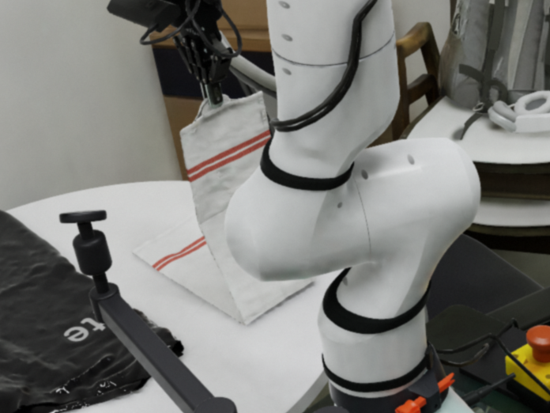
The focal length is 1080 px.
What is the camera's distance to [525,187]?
7.779 feet

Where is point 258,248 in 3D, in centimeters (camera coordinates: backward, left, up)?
(-101.3, 1.5, -4.0)

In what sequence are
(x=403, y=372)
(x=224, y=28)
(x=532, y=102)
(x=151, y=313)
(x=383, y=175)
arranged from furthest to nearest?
(x=224, y=28) > (x=532, y=102) > (x=151, y=313) > (x=403, y=372) > (x=383, y=175)

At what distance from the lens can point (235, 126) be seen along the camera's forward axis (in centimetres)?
155.5

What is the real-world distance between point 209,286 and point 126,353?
191 millimetres

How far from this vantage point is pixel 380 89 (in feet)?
3.086

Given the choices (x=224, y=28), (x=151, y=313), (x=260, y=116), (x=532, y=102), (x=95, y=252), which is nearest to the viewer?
(x=95, y=252)

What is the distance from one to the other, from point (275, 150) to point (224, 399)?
287 mm

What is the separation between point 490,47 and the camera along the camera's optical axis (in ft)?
8.152

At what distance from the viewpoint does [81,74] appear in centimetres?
267.4

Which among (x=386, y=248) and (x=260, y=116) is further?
(x=260, y=116)

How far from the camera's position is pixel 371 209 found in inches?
39.98

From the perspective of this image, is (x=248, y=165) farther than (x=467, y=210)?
Yes

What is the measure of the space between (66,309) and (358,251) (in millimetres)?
824

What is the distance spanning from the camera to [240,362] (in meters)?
1.549

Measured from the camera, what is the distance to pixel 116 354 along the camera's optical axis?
1608 mm

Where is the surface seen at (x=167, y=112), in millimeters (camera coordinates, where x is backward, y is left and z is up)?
(-2918, 289, 253)

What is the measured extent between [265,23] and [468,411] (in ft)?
5.505

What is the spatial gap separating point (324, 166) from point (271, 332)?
0.670m

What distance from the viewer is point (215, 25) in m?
1.445

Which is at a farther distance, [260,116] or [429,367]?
[260,116]

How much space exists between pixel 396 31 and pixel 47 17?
93.7 centimetres

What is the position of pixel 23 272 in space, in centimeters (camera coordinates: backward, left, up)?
(-186.3, 43.3, -11.3)
